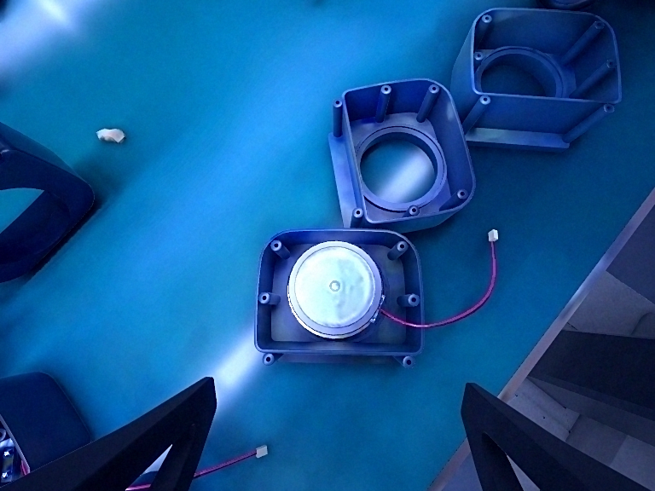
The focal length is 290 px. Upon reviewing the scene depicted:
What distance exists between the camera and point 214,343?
0.562ft

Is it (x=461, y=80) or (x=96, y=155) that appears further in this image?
(x=96, y=155)

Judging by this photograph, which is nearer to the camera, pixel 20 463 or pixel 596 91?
pixel 20 463

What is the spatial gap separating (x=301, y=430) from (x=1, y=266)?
0.623 ft

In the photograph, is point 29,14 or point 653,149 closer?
point 653,149

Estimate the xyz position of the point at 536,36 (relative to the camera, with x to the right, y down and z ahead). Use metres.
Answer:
(0.130, -0.130, 0.183)

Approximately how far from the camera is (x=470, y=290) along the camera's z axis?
17.3cm

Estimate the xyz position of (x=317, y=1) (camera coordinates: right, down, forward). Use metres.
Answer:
(-0.007, -0.183, 0.219)

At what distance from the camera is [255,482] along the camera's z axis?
0.156m

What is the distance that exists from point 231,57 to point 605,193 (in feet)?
0.867

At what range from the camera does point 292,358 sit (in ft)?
0.531

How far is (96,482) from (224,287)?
0.124m

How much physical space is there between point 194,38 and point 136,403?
247 millimetres

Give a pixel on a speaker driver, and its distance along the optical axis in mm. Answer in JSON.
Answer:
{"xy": [334, 292], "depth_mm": 137}

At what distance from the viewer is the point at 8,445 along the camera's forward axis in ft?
0.475

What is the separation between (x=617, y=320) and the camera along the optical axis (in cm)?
64.8

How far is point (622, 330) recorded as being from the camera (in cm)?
64.4

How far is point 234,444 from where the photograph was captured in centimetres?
16.0

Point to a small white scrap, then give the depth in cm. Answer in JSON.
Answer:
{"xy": [109, 135], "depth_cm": 19.7}
